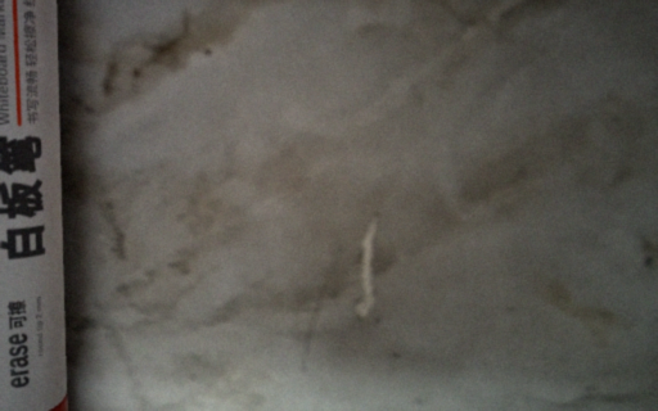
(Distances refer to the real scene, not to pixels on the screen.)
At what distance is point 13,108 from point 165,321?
0.046 m

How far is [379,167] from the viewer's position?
0.371ft

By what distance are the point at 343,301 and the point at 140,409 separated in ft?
0.143

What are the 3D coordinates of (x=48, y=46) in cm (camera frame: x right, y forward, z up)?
(-4.2, 9.7, 2.4)

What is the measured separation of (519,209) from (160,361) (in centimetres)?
7.1

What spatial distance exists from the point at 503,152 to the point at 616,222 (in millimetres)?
25

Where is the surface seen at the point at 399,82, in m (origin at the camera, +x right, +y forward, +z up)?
(0.012, 0.110, 0.021)

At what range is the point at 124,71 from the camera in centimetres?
10.8

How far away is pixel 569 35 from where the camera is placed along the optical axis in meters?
0.109

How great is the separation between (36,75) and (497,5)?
74mm

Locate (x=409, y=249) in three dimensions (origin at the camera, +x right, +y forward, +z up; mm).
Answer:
(14, 116, -8)

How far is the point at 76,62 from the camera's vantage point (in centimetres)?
10.8

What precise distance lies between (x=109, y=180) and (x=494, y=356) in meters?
0.077

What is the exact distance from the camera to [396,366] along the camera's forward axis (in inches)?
4.78

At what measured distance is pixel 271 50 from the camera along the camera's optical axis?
108mm

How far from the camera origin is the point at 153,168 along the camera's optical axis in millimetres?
112

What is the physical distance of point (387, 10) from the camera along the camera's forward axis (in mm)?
107

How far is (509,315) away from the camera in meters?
0.120
